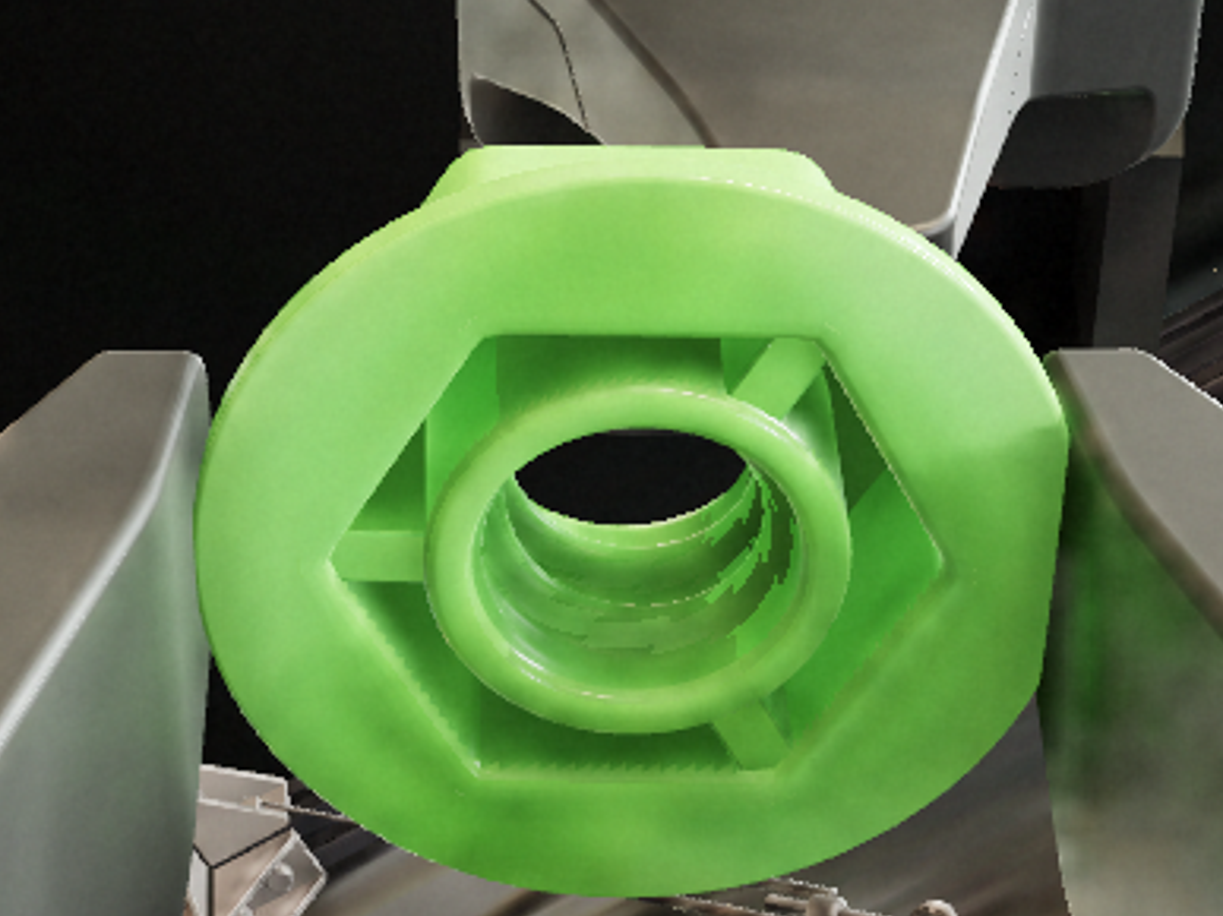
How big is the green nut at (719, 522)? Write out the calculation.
Actual span: about 3.3 cm
Edges: (193, 512), (1058, 530)
Span in the image = sqrt((1058 - 193)^2 + (530 - 512)^2) = 865 px
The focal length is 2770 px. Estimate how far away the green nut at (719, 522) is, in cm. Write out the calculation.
Depth = focal length * actual span / span in the image = 2770 * 3.3 / 865 = 10.6 cm
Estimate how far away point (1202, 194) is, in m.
0.745
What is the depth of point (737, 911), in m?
0.646
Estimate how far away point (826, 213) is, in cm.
9.8
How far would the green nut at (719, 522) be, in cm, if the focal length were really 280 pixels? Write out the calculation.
Depth = focal length * actual span / span in the image = 280 * 3.3 / 865 = 1.1 cm
